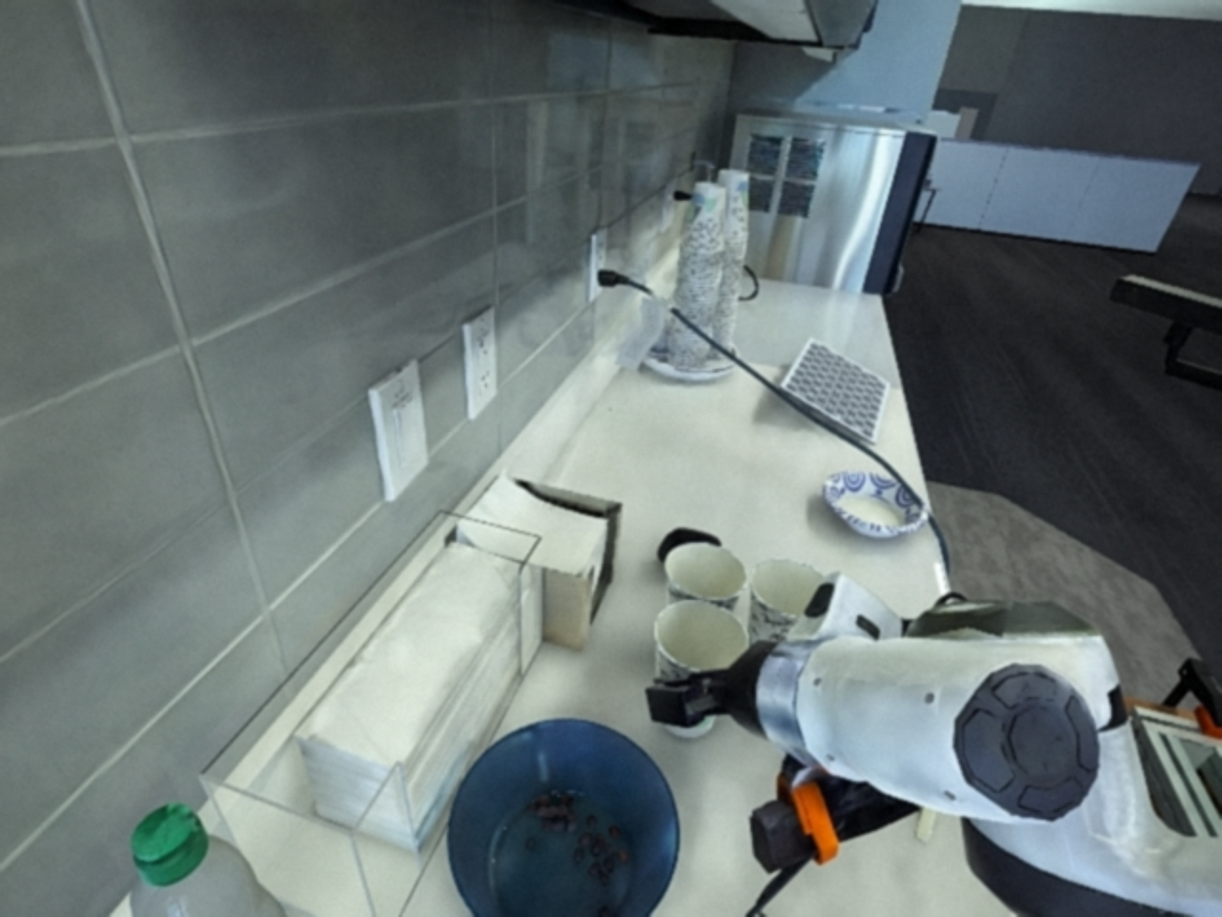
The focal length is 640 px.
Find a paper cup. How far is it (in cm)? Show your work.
Location: (699, 579)
Edge pixels: (664, 573), (748, 580)
Span in pixels = sqrt((748 - 664)**2 + (580 - 573)**2) = 84 px
Physical span ~ 8.9 cm
Distance from the camera = focal length * physical span / span in pixels = 640 * 8.9 / 84 = 67.8 cm
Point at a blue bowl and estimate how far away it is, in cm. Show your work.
Location: (497, 881)
Edge pixels: (449, 817), (677, 817)
Span in pixels = 677 - 449 = 228 px
Physical span ~ 17.6 cm
Distance from the camera = focal length * physical span / span in pixels = 640 * 17.6 / 228 = 49.4 cm
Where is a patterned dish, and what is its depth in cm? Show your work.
Location: (894, 512)
Edge pixels: (828, 504), (926, 504)
Span in pixels = 926 - 828 = 98 px
Physical span ~ 14.9 cm
Distance from the camera = focal length * physical span / span in pixels = 640 * 14.9 / 98 = 97.3 cm
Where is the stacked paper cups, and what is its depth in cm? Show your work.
Location: (692, 266)
Edge pixels: (677, 254), (723, 261)
Span in pixels = sqrt((723 - 677)**2 + (261 - 254)**2) = 47 px
Physical span ~ 9.0 cm
Distance from the camera = focal length * physical span / span in pixels = 640 * 9.0 / 47 = 122.6 cm
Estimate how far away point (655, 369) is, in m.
1.337
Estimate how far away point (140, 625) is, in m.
0.365
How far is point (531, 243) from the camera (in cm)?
80.1
